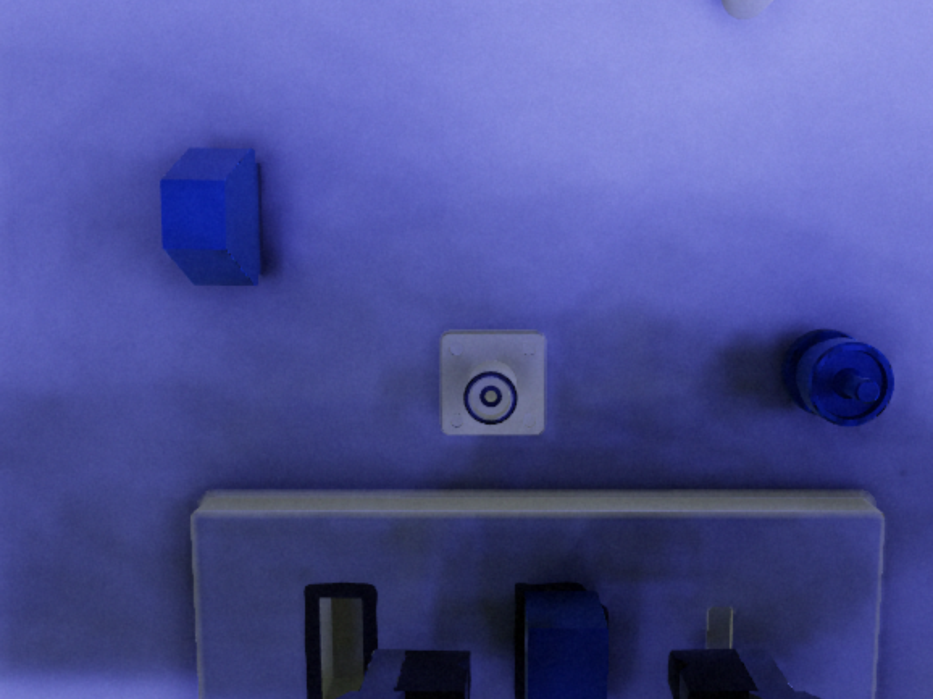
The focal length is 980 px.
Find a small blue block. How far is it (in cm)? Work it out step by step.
Location: (228, 242)
Opposite edges: (211, 148), (211, 285)
Apparent size = 285 - 148 = 137 px
True size ≈ 2.1 cm
Distance = focal length × true size / apparent size = 980 × 2.1 / 137 = 15.0 cm
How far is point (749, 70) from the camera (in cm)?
16.2
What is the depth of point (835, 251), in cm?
16.6
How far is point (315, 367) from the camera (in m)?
0.169
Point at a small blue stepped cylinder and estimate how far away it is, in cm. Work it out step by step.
Location: (827, 388)
Opposite edges: (786, 352), (887, 403)
Apparent size = √((887 - 786)² + (403 - 352)²) = 113 px
True size ≈ 1.9 cm
Distance = focal length × true size / apparent size = 980 × 1.9 / 113 = 16.5 cm
